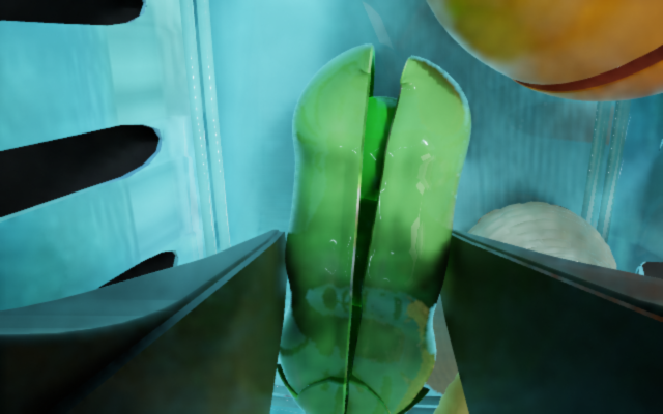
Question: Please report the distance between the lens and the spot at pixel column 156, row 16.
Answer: It's roughly 0.113 meters from the lens.

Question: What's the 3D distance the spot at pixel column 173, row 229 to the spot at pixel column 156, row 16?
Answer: About 0.052 meters.

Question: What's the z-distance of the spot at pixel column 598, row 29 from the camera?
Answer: 0.061 meters or so.

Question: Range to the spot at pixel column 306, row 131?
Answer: It's about 0.083 meters away.

